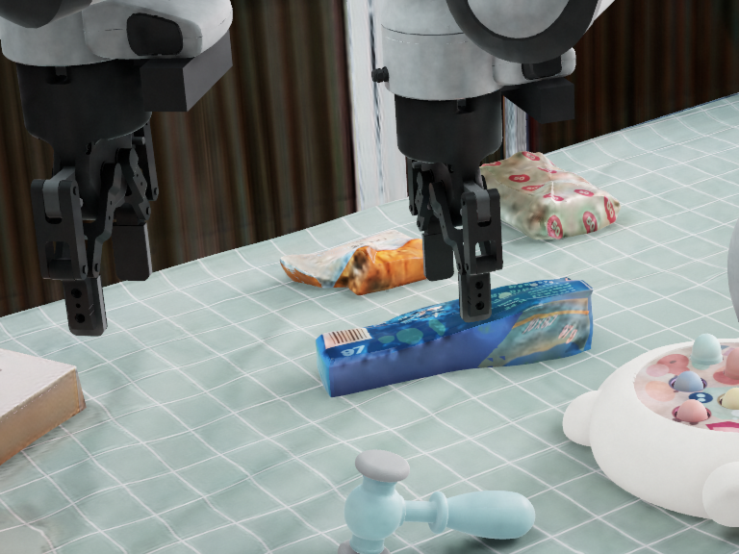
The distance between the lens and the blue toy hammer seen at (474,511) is 3.6 feet.
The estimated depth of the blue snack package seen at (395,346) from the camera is 4.4 feet.
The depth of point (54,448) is 4.2 feet.
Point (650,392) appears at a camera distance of 4.0 feet.
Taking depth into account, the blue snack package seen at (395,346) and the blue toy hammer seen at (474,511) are 0.8 feet apart.
